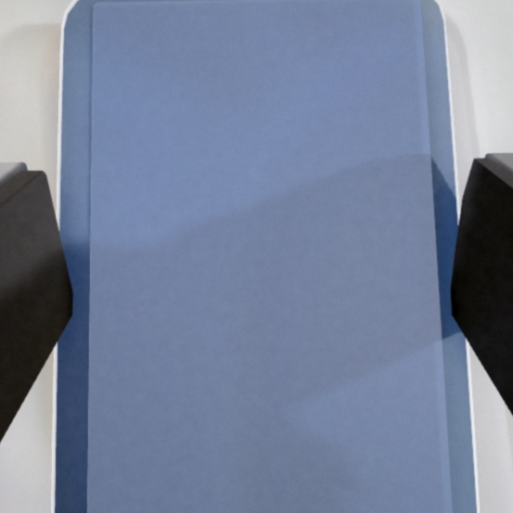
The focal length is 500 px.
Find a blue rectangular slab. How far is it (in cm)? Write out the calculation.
Position in the image: (224, 365)
Endpoints: (89, 254), (436, 254)
Size in the image = 436 - 89 = 347 px
Real size ~ 5.3 cm
Distance = focal length * real size / size in the image = 500 * 5.3 / 347 = 7.6 cm
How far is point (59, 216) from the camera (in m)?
0.078
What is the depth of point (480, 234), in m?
0.066
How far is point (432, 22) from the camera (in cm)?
8.1
